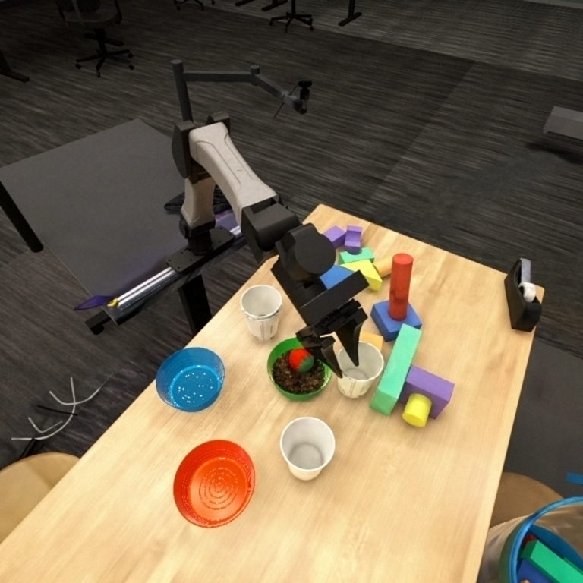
Looking at this picture, how long is the long green block at (x=408, y=341)?
A: 16.6 cm
B: 9.2 cm
A
which is nearer, the blue bowl at (x=181, y=385) or the orange bowl at (x=200, y=476)
A: the blue bowl
B: the orange bowl
B
How far does the camera sit from the red cylinder block at (x=404, y=263)?
A: 112.7 cm
B: 67.4 cm
C: 40.3 cm
B
teleop here, will the orange bowl at (x=200, y=476) fit between the pads at 30 cm open?
A: No
B: Yes
B
